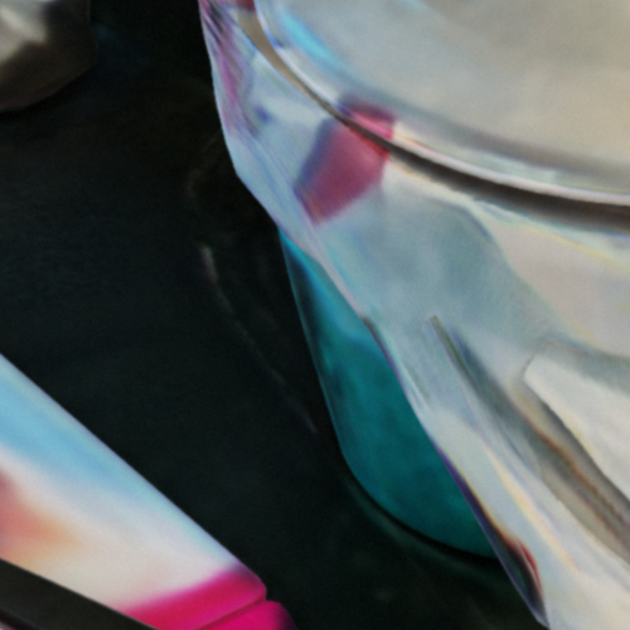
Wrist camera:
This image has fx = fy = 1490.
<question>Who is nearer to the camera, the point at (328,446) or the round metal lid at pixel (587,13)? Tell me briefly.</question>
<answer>Pretty sure it's the round metal lid at pixel (587,13).</answer>
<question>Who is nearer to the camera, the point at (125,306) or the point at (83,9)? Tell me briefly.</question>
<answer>Pretty sure it's the point at (125,306).</answer>
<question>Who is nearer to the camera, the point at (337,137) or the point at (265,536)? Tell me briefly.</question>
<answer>Pretty sure it's the point at (337,137).</answer>
